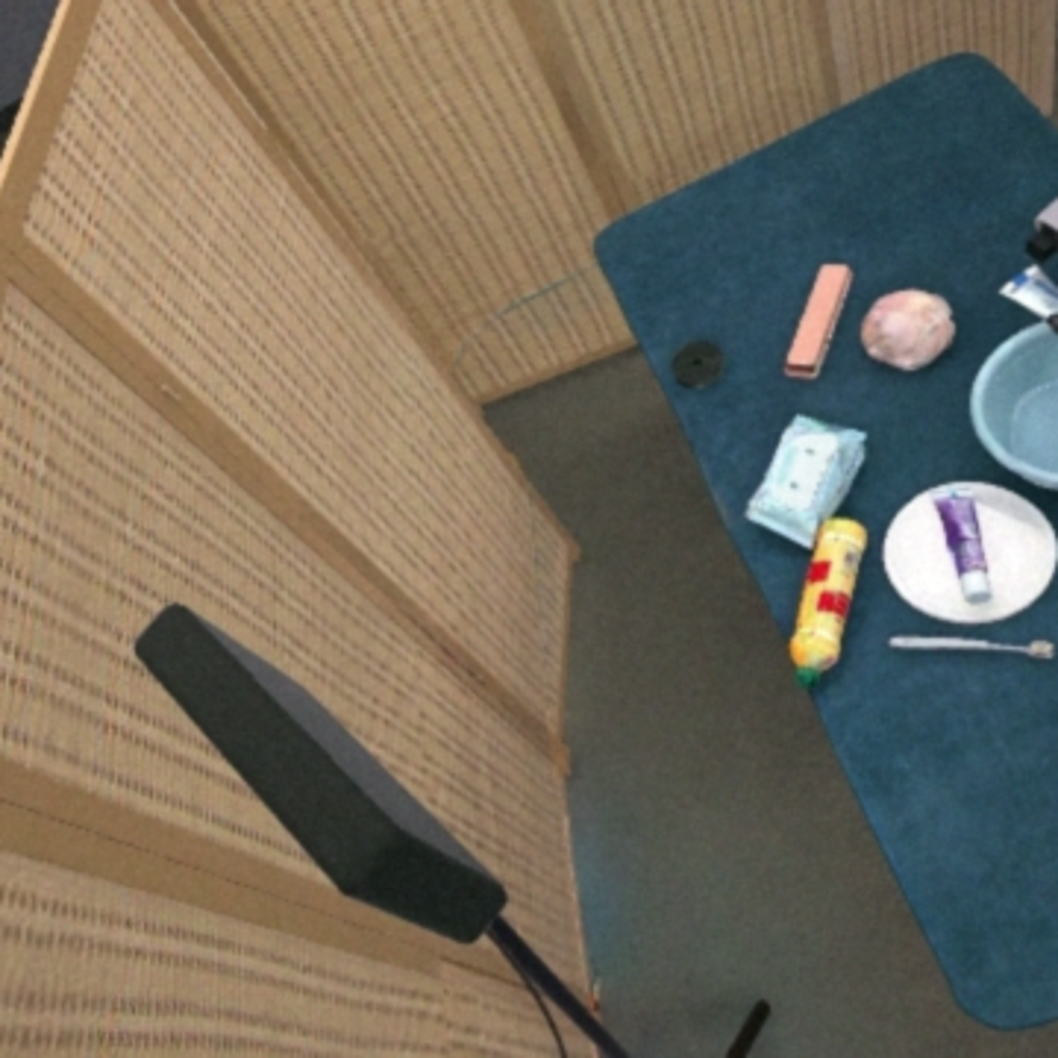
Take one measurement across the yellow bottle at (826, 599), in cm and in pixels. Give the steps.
Actual size ~ 21.0 cm
Opposite edges: (810, 666), (846, 520)
Apparent size = sqrt((846 - 810)**2 + (666 - 520)**2) = 150 px
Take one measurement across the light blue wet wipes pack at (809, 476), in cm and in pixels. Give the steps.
Actual size ~ 11.1 cm
Opposite edges: (772, 458), (845, 494)
Apparent size = sqrt((845 - 772)**2 + (494 - 458)**2) = 81 px
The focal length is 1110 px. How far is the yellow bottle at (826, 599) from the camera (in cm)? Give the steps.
Depth = focal length * actual size / apparent size = 1110 * 21.0 / 150 = 155.4 cm
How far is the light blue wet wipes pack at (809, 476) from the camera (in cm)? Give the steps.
Depth = focal length * actual size / apparent size = 1110 * 11.1 / 81 = 152.1 cm
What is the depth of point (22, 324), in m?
1.02
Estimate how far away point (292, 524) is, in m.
1.43
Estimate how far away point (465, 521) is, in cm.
199.9
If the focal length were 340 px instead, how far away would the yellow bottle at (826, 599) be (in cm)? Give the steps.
Depth = focal length * actual size / apparent size = 340 * 21.0 / 150 = 47.6 cm
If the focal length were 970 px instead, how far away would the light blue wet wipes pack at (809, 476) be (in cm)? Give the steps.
Depth = focal length * actual size / apparent size = 970 * 11.1 / 81 = 132.9 cm
